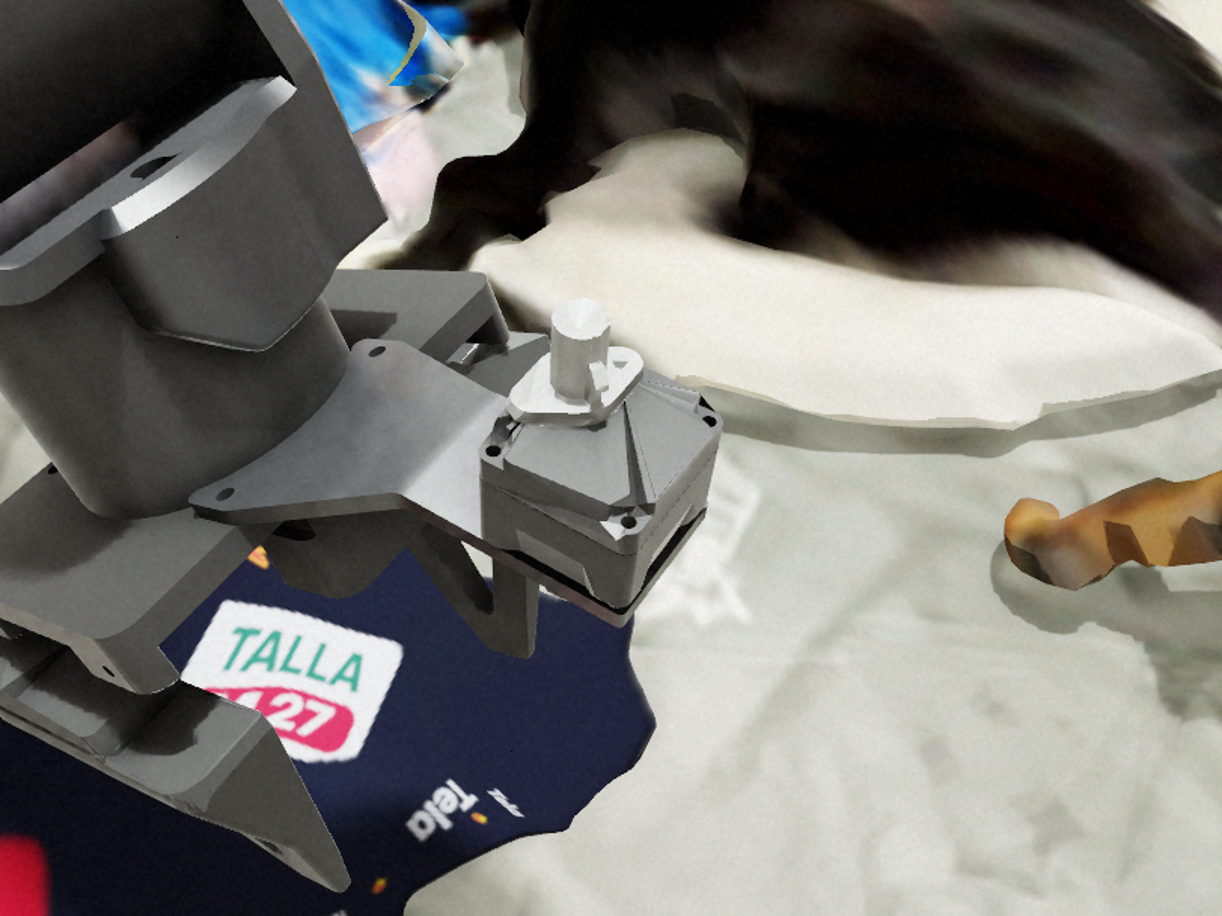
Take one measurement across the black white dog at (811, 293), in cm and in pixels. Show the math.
True size ~ 32.1 cm
Edge pixels: (537, 209), (1143, 395)
Size in the image = sqrt((1143 - 537)**2 + (395 - 209)**2) = 634 px
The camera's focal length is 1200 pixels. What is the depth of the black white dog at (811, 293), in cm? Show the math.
Depth = focal length * true size / size in the image = 1200 * 32.1 / 634 = 60.8 cm
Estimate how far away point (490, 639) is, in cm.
30.4
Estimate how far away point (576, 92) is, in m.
0.629
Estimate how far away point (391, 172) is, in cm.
70.2
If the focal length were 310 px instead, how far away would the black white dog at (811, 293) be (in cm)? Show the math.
Depth = focal length * true size / size in the image = 310 * 32.1 / 634 = 15.7 cm
